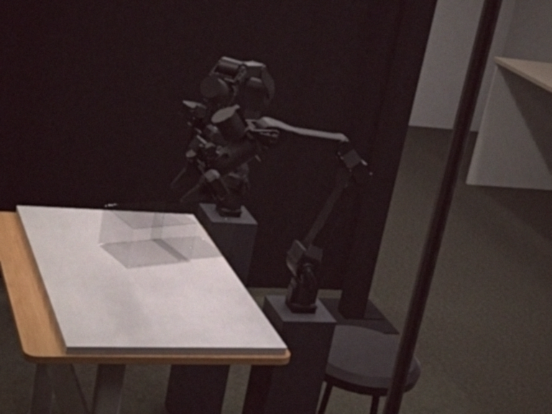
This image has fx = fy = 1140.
1. is the clear plastic box at pixel (204, 233) behind the spot at pixel (360, 406) depth-wise
No.
2. the spot at pixel (311, 392) further from lens than the spot at pixel (145, 179)
No.
3. Please report the distance between the lens and the spot at pixel (178, 305).
About 2.71 m.
4. Judging from the image, how far is the spot at pixel (364, 264) from the spot at pixel (178, 305)?
About 1.80 m.
5. Is the spot at pixel (223, 302) further back in the scene than the spot at pixel (364, 264)?
No.
6. What is the distance between the camera and the spot at pixel (16, 146)?
About 4.00 m.
